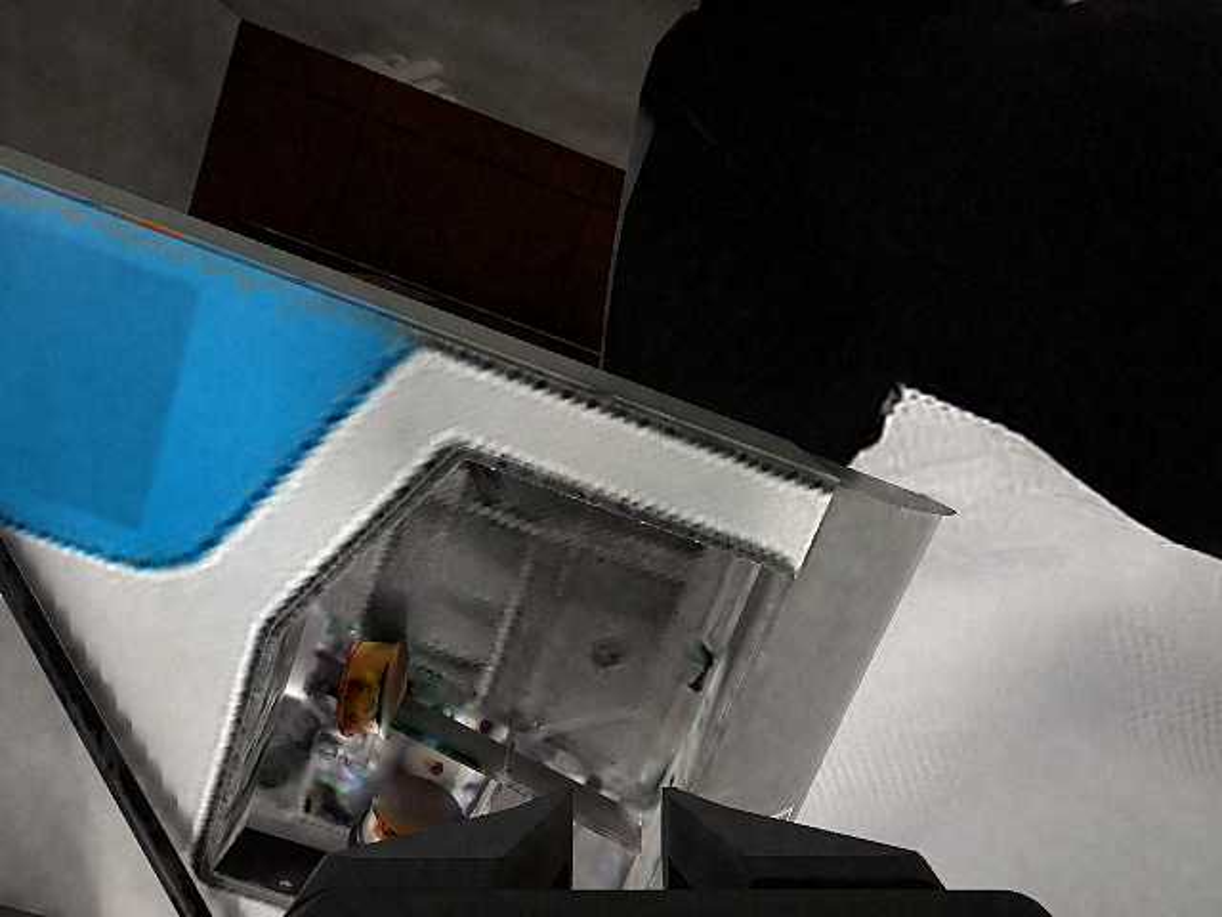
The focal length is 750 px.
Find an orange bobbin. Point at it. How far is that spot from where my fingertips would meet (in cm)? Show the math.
Where the fingertips would meet: at (617, 821), depth ≈ 14.4 cm
Orange bobbin: at (373, 707), depth ≈ 15.4 cm
Forward = object depth − fingertip depth = 15.4 − 14.4 = 1.0 cm
Right of the fingertips ≈ -5.0 cm
Down from the fingertips ≈ -1.9 cm
Total distance = √(forward² + right² + down²) = √(1.0² + (-5.0)² + (-1.9)²) = 5.4 cm
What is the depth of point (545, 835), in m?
0.10
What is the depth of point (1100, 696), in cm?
29.7
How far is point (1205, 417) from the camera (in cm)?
23.7
